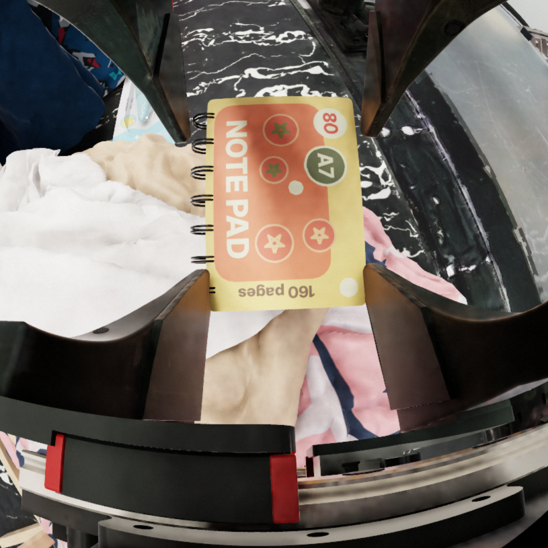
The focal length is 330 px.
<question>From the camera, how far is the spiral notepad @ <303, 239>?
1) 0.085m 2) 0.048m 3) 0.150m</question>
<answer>3</answer>
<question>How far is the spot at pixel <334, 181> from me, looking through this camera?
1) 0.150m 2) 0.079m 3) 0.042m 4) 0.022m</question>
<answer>1</answer>
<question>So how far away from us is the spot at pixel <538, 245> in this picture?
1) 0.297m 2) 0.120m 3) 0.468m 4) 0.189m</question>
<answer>1</answer>
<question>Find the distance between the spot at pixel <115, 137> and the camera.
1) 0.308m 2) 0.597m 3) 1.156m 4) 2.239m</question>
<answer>1</answer>
